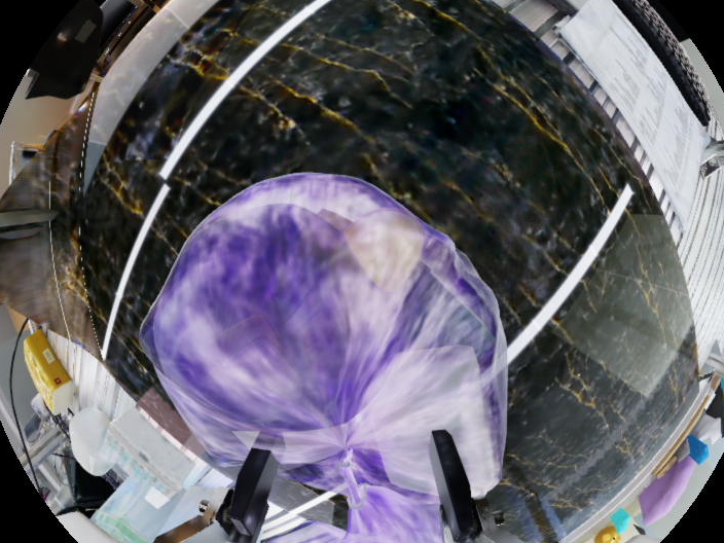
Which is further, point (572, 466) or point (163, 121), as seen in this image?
point (572, 466)

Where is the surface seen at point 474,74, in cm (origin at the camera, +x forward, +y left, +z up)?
(16.9, -9.0, 16.1)

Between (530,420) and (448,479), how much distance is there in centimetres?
21.6

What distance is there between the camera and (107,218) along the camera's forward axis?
19.7 cm

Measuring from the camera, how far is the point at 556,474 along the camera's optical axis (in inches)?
9.54

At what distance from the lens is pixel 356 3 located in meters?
0.159

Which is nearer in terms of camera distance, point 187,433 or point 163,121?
point 163,121

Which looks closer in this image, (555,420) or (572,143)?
(572,143)

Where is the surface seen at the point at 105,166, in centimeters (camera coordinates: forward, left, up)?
(18.8, 27.8, 11.3)

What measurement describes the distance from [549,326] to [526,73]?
22.9cm

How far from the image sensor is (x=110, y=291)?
211 mm

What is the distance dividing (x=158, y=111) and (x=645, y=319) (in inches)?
22.73

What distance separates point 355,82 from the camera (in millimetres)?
175

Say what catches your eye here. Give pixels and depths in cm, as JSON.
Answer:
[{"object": "printed sheet", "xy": [585, 50], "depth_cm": 14.9}, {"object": "white tip box", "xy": [133, 430], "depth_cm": 21.2}]

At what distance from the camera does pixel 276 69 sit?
0.173m

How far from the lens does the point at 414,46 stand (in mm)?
167

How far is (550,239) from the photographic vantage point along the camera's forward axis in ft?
0.625

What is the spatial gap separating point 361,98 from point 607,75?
277mm
